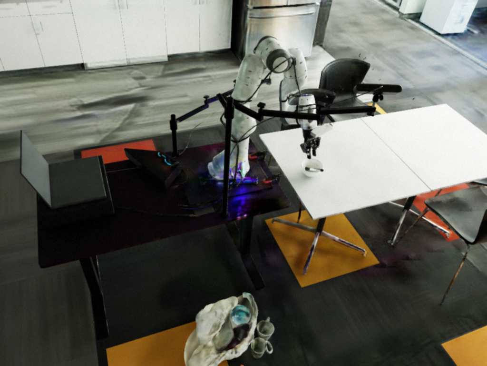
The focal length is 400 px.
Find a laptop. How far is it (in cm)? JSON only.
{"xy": [52, 188], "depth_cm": 186.2}
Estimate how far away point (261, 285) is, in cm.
250.3
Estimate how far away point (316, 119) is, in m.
1.525
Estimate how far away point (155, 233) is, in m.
1.848
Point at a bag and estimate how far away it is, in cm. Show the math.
Position in the image: (236, 319)
Opposite edges: (185, 345), (256, 318)
Apparent span = sqrt((256 - 185)^2 + (345 - 318)^2) = 76 px
Real span ≈ 41.5 cm
Depth = focal length * real span / apparent span = 400 * 41.5 / 76 = 218.4 cm
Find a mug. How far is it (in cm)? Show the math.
Position in the image: (267, 330)
Opposite edges: (261, 321), (269, 338)
Apparent span = sqrt((269 - 261)^2 + (338 - 321)^2) = 19 px
Real span ≈ 10.1 cm
Depth = focal length * real span / apparent span = 400 * 10.1 / 19 = 212.6 cm
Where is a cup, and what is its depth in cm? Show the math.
Position in the image: (259, 345)
Opposite edges: (251, 350), (270, 343)
Apparent span = sqrt((270 - 251)^2 + (350 - 343)^2) = 20 px
Real span ≈ 11.1 cm
Depth = focal length * real span / apparent span = 400 * 11.1 / 20 = 222.0 cm
